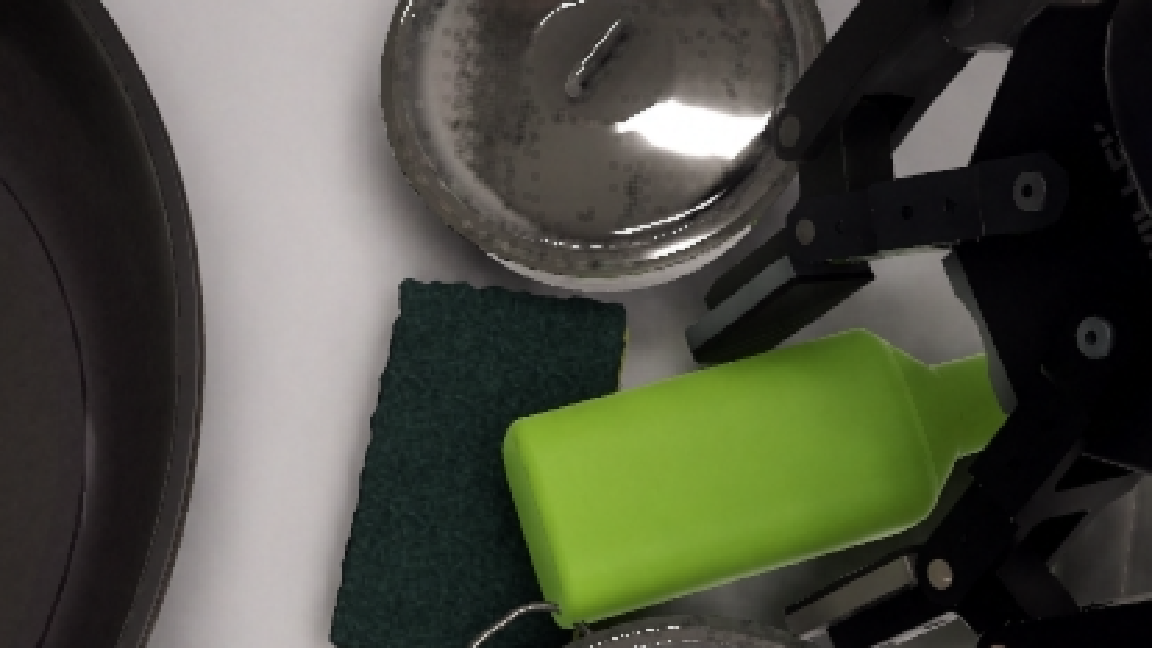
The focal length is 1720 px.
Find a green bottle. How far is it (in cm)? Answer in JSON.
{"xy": [841, 421], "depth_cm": 34.5}
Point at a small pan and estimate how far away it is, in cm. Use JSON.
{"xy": [552, 276], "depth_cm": 38.1}
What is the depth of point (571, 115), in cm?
37.3
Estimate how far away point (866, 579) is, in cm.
32.2
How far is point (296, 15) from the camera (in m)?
0.419
